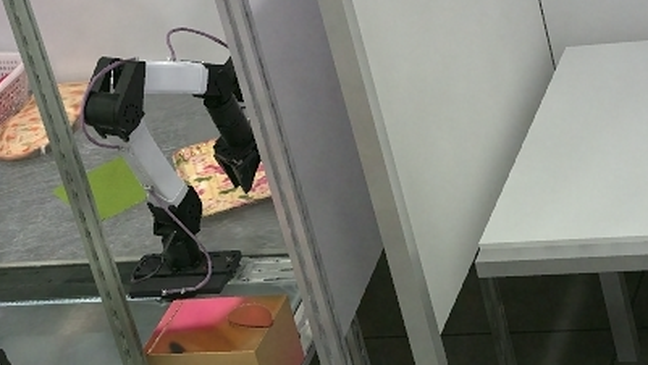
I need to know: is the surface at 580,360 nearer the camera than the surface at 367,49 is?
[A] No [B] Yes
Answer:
[A] No
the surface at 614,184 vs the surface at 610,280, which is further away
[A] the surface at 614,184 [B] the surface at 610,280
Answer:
[B] the surface at 610,280
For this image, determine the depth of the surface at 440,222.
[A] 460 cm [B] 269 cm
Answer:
[A] 460 cm
